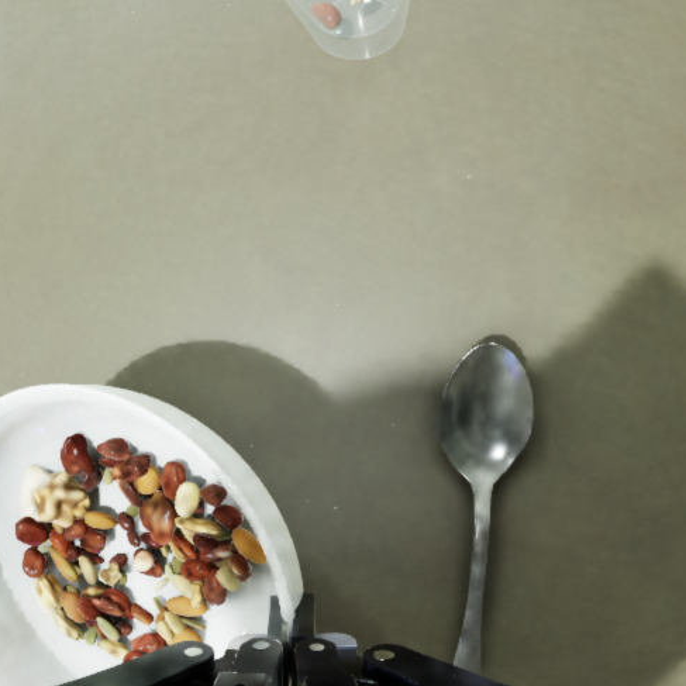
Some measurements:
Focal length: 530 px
### Measured only along the gripper's pointing direction, how far away from the fingertips is the silver spoon at [497, 382]? (Unit: centimeters)
Approximately 3.3 cm

### what correction lines the end effector up with the cranberry at [211, 492]? horizontal and vertical
(Unit: centimeters)
Left 3.1 cm / up 4.4 cm

### If the end effector travels 0.9 cm straight along where it's pointed, does it stop short of the cranberry at [211, 492]? Answer yes or no.
Yes

